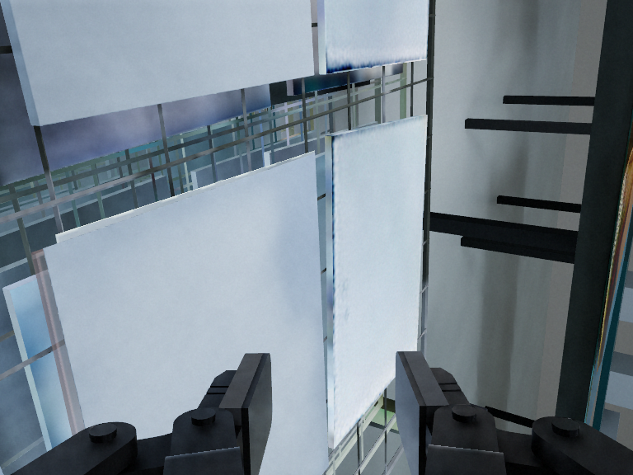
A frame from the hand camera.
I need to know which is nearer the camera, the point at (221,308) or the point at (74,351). point at (74,351)
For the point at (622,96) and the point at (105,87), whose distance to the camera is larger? point at (622,96)
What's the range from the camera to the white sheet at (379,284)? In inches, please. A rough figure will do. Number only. 18
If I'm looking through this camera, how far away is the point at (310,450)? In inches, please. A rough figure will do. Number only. 15
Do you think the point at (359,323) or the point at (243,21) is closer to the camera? point at (243,21)
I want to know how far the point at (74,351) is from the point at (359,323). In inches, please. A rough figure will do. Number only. 10
